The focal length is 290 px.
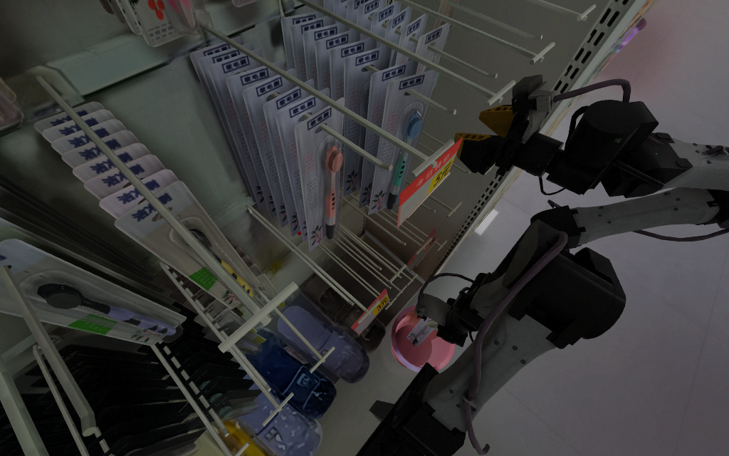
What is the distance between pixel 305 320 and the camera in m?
0.98

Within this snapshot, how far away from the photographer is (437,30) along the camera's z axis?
31.7cm

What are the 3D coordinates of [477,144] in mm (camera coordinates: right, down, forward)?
(170, -126, 440)

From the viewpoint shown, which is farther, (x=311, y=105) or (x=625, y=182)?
(x=625, y=182)

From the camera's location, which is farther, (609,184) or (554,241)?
(609,184)

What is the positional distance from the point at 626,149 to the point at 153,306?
583 mm

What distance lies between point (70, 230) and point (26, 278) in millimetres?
98

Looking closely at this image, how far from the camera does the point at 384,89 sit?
0.29 m

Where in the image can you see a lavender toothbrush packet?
(50,294)

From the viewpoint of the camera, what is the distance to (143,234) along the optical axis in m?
0.20

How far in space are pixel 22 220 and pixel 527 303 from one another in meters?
0.44

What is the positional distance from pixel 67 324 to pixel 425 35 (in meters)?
0.42

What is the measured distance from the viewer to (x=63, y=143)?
0.22m

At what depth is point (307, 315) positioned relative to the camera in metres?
0.99

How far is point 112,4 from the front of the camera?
0.21 meters

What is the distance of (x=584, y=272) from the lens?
294 mm

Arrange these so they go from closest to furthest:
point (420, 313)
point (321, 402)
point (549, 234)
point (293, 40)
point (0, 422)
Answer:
1. point (293, 40)
2. point (549, 234)
3. point (0, 422)
4. point (420, 313)
5. point (321, 402)

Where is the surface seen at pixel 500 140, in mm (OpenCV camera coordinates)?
(198, -128, 427)
